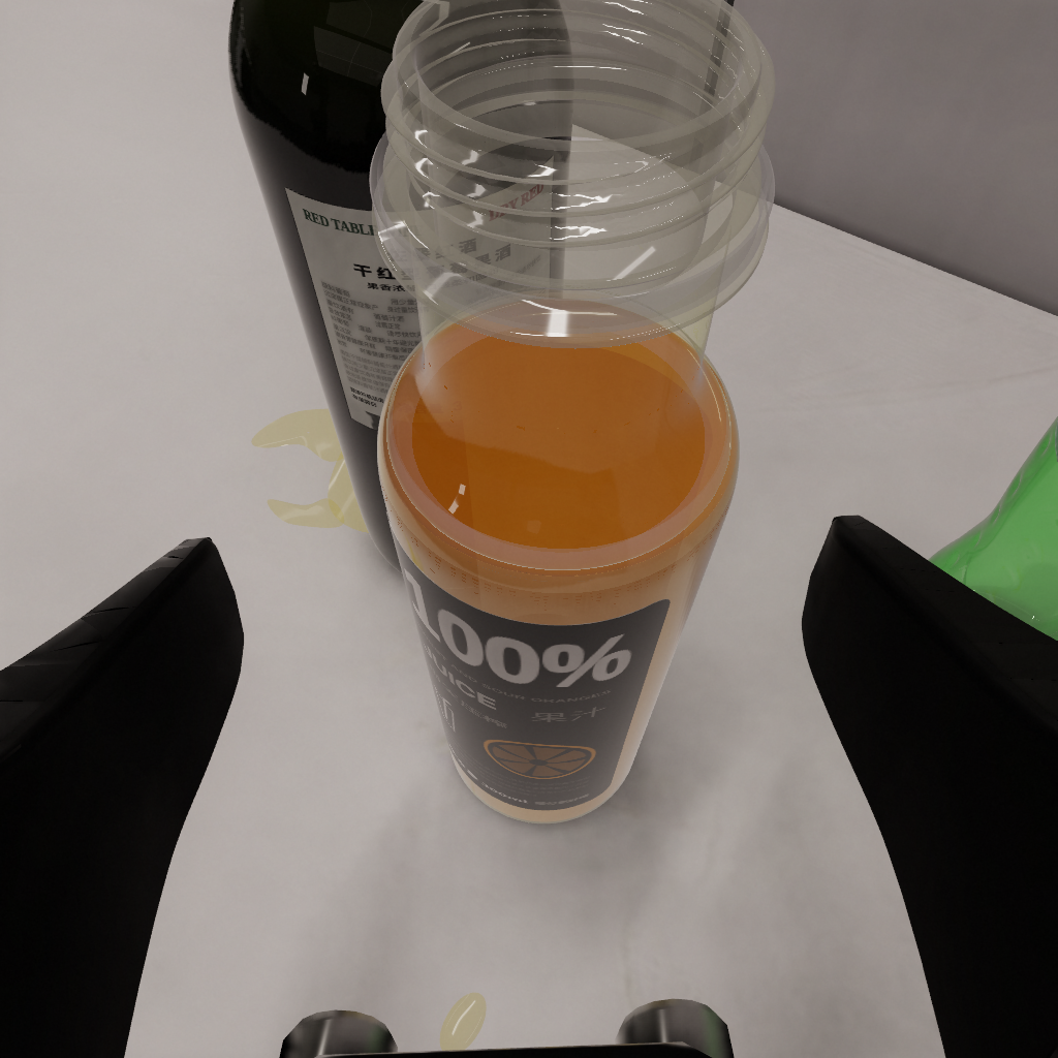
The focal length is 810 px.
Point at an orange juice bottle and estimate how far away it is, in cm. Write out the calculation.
Location: (550, 580)
Endpoints: (382, 409), (734, 412)
Apparent size = sqrt((734 - 382)**2 + (412 - 409)**2) = 352 px
Real size ~ 4.8 cm
Depth = focal length * real size / apparent size = 810 * 4.8 / 352 = 11.0 cm
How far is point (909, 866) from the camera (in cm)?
9.6
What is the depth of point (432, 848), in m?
0.211
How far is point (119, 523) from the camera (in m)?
0.265
